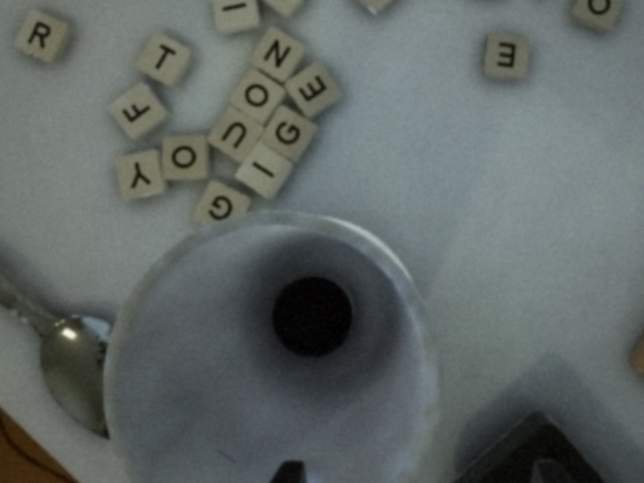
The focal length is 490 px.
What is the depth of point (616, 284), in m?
0.217
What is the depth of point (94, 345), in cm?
21.3
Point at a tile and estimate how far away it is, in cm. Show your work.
Location: (243, 3)
Edge pixels: (213, 13), (258, 5)
Size in the image = sqrt((258 - 213)^2 + (13 - 5)^2) = 46 px
True size ≈ 2.0 cm
Depth = focal length * true size / size in the image = 490 * 2.0 / 46 = 21.3 cm
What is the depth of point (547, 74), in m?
0.223
